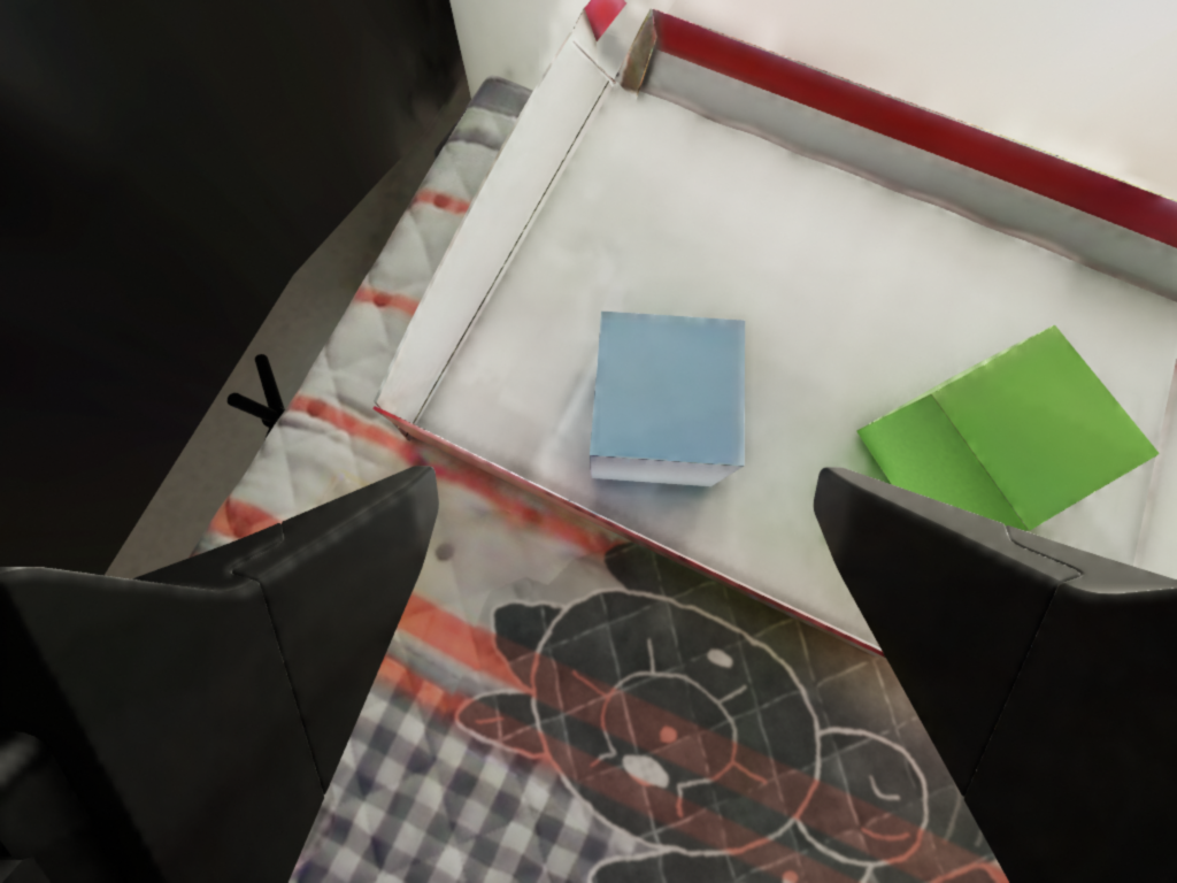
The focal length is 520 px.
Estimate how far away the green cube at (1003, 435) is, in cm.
18.7
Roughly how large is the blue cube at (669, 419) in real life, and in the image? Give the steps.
Actual size ≈ 7.5 cm
Edges: (665, 482), (676, 316)
Size in the image = sqrt((676 - 665)^2 + (482 - 316)^2) = 166 px
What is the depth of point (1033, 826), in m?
0.06
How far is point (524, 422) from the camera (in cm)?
26.2
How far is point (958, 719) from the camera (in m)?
0.07
